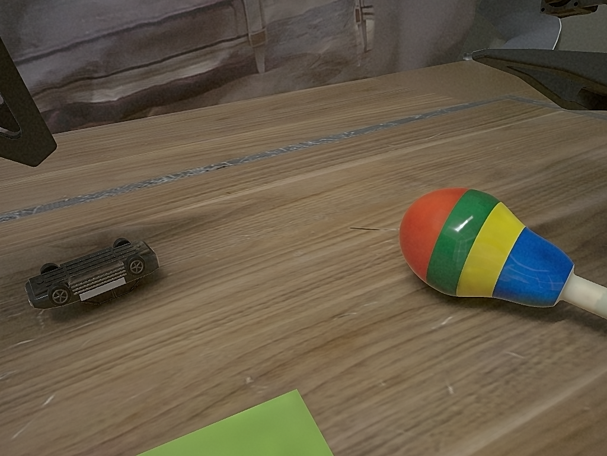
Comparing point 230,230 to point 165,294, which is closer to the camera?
point 165,294

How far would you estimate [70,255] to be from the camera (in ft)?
1.070

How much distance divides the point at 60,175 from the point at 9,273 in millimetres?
192

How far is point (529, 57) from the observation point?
0.189 m

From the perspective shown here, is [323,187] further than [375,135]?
No

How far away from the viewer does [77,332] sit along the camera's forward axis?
0.251m

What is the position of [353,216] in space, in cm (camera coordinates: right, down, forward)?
(3.9, -0.9, 35.0)

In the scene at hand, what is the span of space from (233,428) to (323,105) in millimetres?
578

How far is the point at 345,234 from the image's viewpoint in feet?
1.071

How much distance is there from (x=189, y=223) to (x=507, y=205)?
251 mm

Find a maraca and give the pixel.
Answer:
(433, 240)

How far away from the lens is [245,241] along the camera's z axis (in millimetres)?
328

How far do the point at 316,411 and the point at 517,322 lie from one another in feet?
0.389

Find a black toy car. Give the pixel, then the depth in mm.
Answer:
(106, 272), 262 mm

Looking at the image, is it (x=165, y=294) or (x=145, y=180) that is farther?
(x=145, y=180)

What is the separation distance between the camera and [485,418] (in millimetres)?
187

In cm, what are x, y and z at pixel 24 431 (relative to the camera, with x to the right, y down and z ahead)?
(-12.3, 8.9, 19.6)

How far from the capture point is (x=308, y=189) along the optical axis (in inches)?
15.79

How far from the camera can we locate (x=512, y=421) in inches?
7.29
